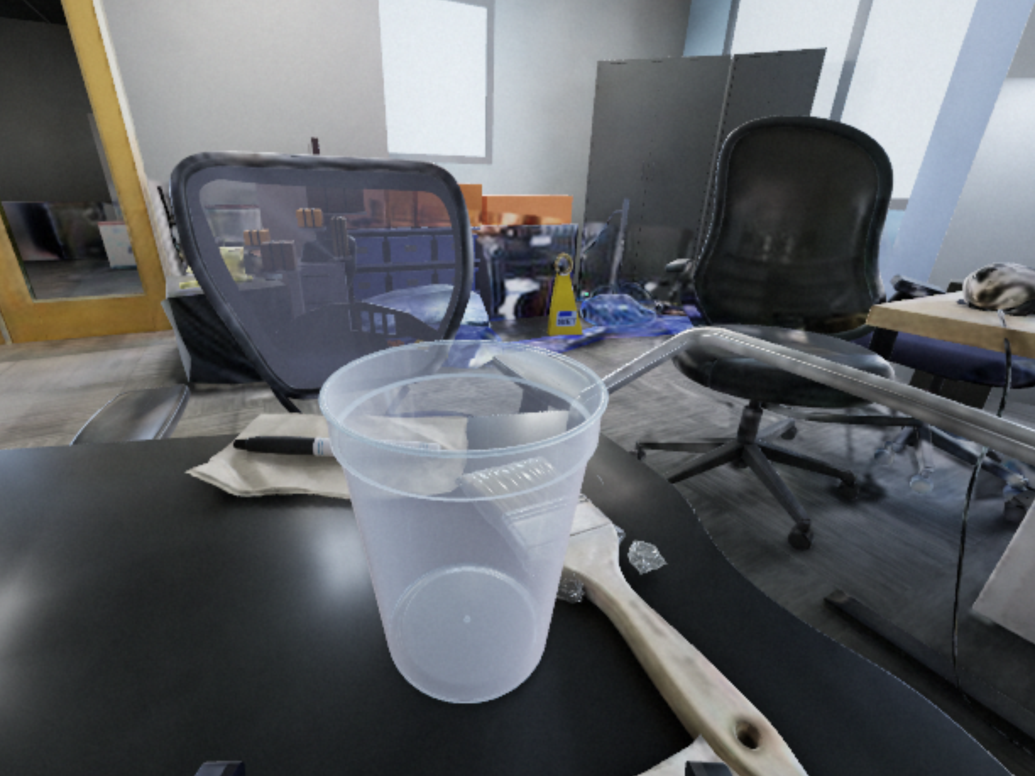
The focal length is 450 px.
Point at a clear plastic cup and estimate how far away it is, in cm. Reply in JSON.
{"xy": [410, 442], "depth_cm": 19.5}
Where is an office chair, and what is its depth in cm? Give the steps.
Location: (252, 234)
Edge pixels: (209, 302), (456, 181)
Span in pixels = sqrt((456 - 209)^2 + (302 - 181)^2) = 275 px
Actual span ≈ 49.9 cm
Distance from the camera = focal length * actual span / span in pixels = 450 * 49.9 / 275 = 81.7 cm
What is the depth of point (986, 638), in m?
0.987
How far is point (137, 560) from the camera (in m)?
0.227
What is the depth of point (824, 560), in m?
1.195
